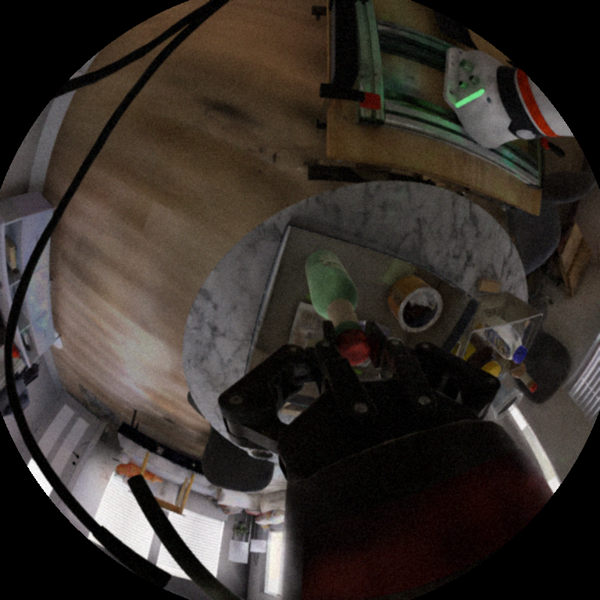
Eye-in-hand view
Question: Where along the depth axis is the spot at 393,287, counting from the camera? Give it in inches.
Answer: 14.3

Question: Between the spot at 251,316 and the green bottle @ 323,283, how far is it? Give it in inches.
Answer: 8.9

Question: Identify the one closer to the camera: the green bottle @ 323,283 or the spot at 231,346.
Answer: green bottle @ 323,283

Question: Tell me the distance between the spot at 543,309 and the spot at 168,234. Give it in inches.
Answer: 87.1

